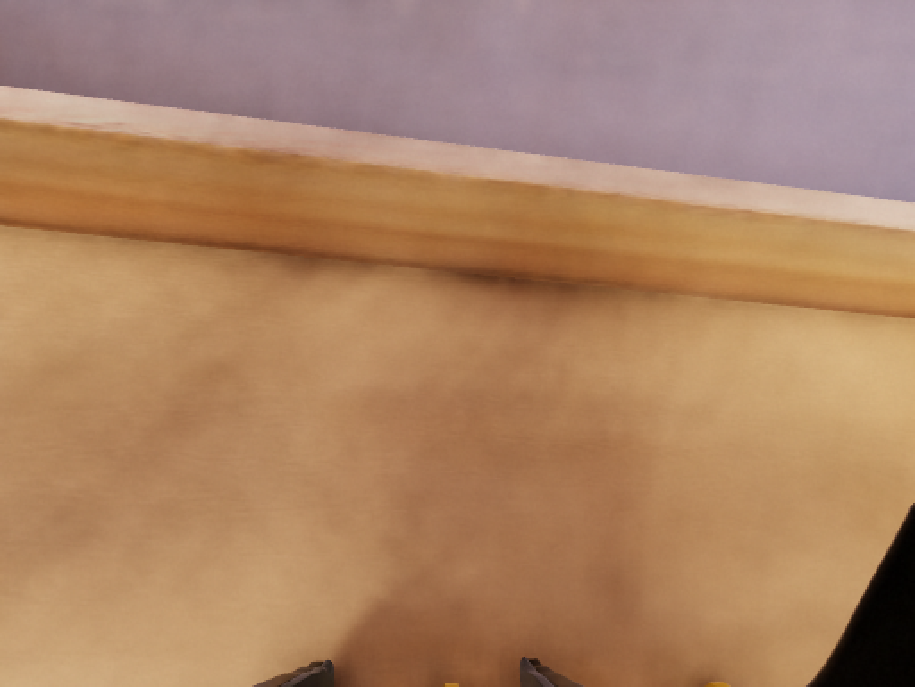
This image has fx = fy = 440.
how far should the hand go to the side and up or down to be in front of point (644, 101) right: 3.4 inches, up: 5.9 inches
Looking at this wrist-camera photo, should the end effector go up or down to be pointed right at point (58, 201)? up
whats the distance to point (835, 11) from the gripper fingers 9.6 inches
